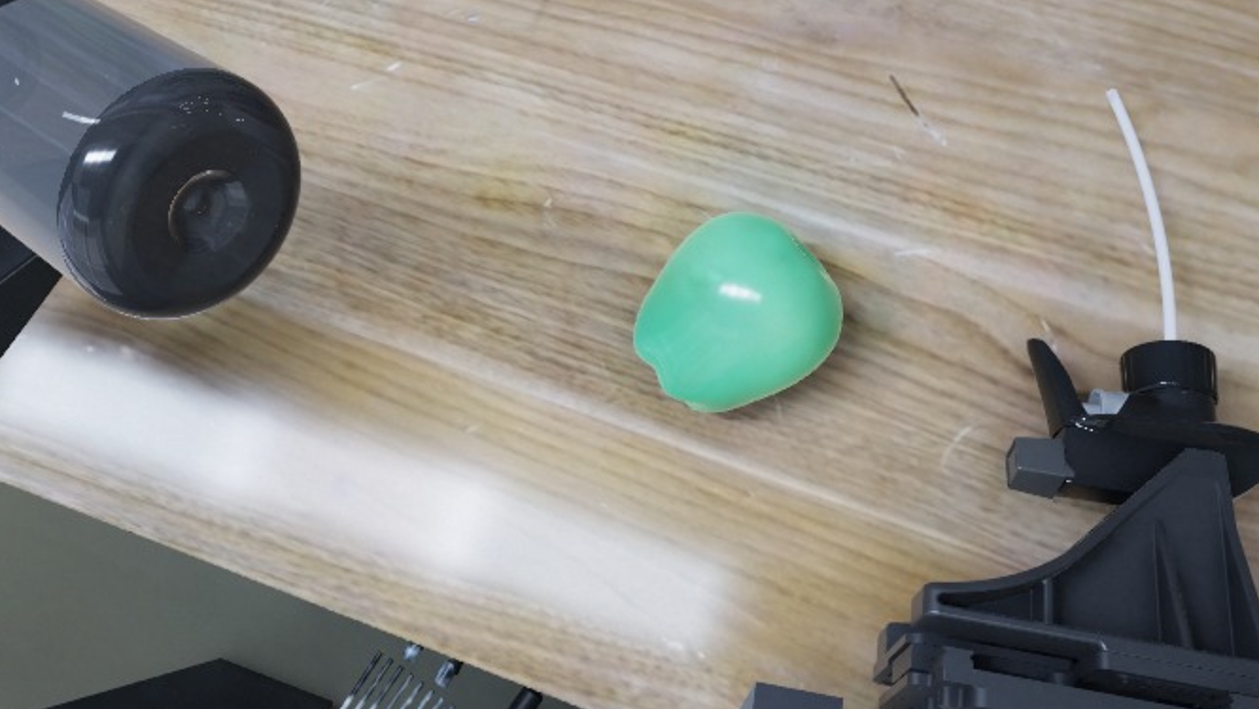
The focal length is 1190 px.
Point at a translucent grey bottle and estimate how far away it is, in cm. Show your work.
Position in the image: (201, 180)
Opposite edges: (17, 247), (180, 43)
Size in the image = sqrt((180 - 17)^2 + (247 - 43)^2) = 261 px
Physical size ≈ 6.2 cm
Depth = focal length * physical size / size in the image = 1190 * 6.2 / 261 = 28.3 cm
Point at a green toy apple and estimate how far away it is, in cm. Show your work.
Position in the image: (747, 343)
Opposite edges: (663, 391), (807, 247)
Size in the image = sqrt((807 - 663)^2 + (391 - 247)^2) = 204 px
Physical size ≈ 7.4 cm
Depth = focal length * physical size / size in the image = 1190 * 7.4 / 204 = 43.2 cm
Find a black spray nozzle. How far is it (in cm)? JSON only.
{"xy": [1176, 379], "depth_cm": 41.9}
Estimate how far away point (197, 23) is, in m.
0.54
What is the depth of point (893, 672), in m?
0.39
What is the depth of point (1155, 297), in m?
0.47
